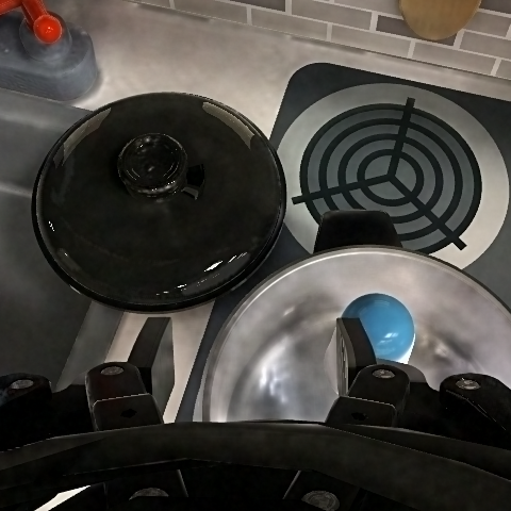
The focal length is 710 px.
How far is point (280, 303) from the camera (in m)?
0.28
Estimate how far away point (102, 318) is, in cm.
31.7
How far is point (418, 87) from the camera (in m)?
0.38
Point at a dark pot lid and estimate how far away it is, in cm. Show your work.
Pixel: (141, 172)
Endpoints: (32, 202), (286, 202)
Span in pixels = 286 - 32 = 254 px
True span: about 11.8 cm
Depth = focal length * true span / span in pixels = 710 * 11.8 / 254 = 33.0 cm
